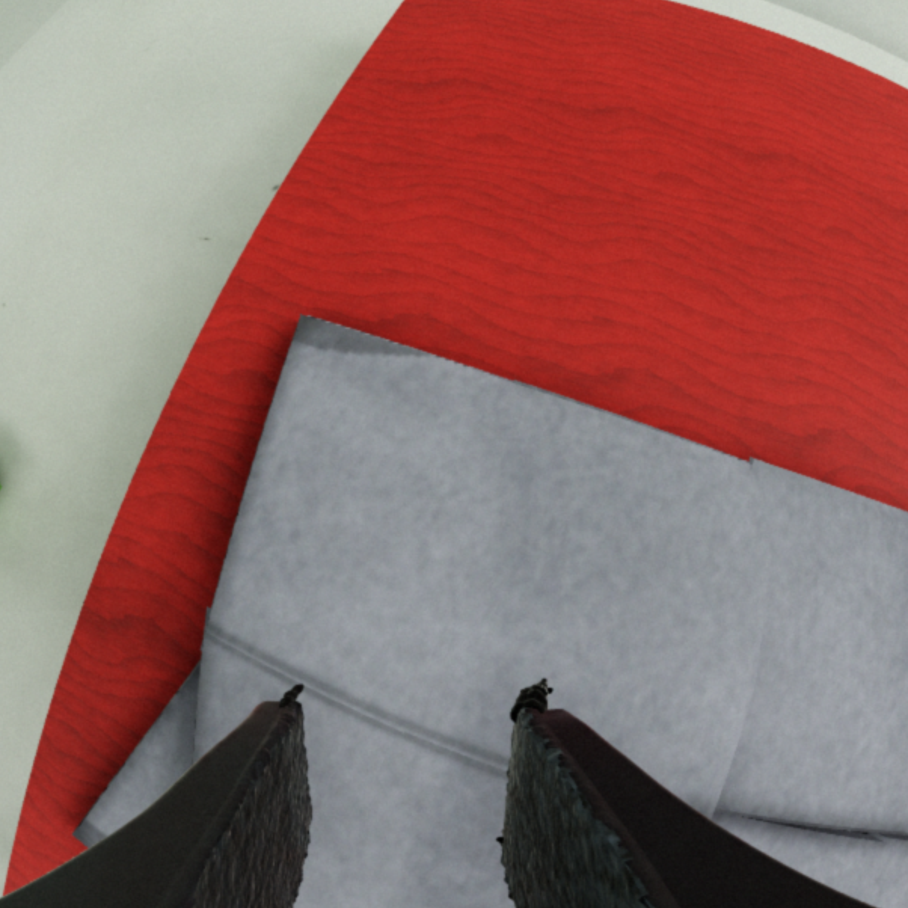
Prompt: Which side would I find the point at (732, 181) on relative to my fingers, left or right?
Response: right

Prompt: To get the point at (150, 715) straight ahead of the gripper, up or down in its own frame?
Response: down

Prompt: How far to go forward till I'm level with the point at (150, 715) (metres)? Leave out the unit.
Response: 0.07

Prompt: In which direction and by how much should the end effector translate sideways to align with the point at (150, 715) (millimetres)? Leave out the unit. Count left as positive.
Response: +69

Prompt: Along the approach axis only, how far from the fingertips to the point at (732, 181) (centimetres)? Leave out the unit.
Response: 12

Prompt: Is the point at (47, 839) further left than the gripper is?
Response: yep

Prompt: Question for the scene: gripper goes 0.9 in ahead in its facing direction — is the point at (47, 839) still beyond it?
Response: yep

